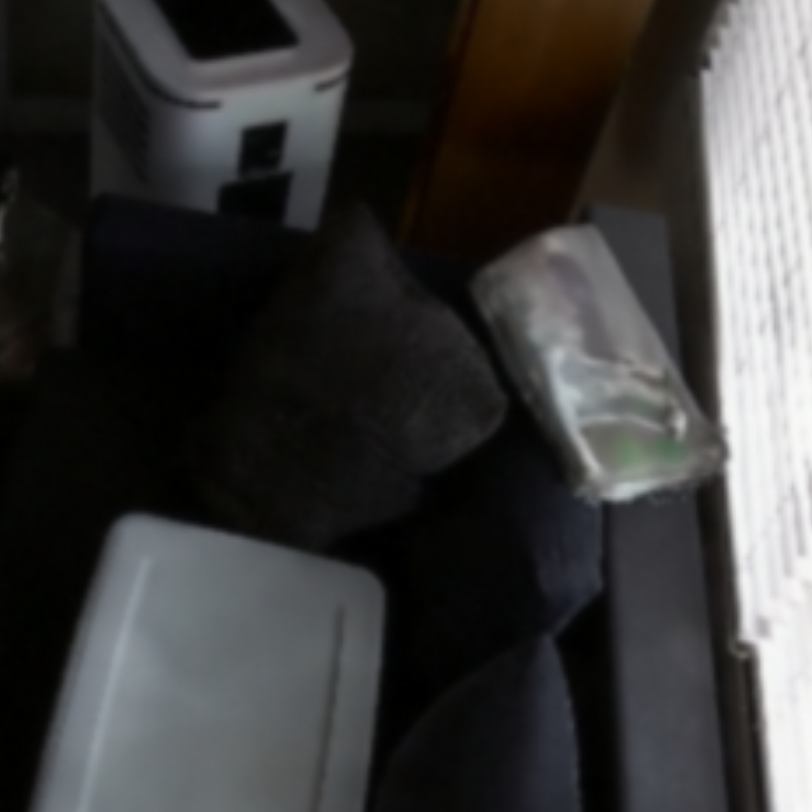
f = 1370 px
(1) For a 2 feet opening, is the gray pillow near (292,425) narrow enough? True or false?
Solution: true
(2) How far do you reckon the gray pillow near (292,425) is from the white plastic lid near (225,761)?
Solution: 1.7 feet
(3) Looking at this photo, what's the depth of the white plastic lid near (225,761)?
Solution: 5.9 feet
